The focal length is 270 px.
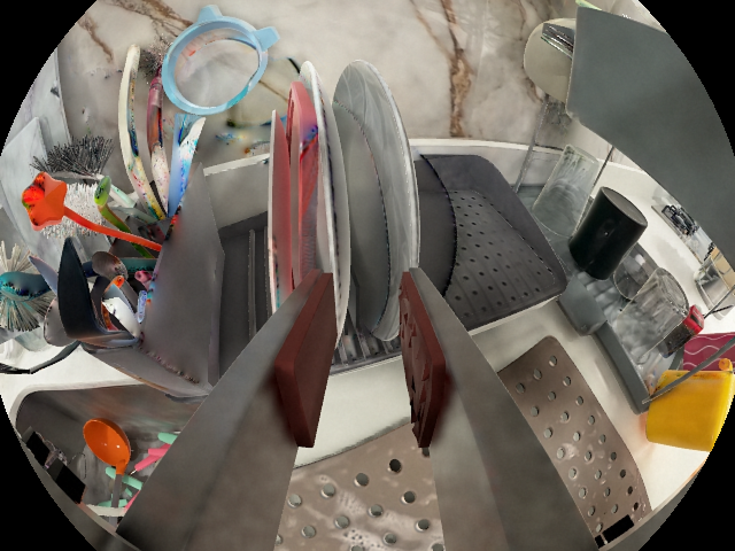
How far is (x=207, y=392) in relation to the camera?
171 millimetres

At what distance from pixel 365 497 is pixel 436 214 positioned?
0.305 m

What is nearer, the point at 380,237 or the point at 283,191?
the point at 283,191

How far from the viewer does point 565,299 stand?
0.831 feet

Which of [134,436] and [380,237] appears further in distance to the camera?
[134,436]

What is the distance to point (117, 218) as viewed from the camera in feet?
0.396

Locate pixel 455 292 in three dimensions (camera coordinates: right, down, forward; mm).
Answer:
(81, 15, 236)

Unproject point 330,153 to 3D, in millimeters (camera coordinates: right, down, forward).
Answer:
(-14, -45, 90)

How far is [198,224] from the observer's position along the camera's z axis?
209 millimetres

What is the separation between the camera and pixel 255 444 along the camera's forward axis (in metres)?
0.026

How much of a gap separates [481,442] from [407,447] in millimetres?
188

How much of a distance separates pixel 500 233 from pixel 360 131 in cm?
21.3

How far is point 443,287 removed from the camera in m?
0.239

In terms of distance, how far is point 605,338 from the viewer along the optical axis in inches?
8.61

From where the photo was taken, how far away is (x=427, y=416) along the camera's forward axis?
0.037 meters

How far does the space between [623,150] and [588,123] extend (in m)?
0.043

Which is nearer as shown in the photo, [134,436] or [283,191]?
[283,191]
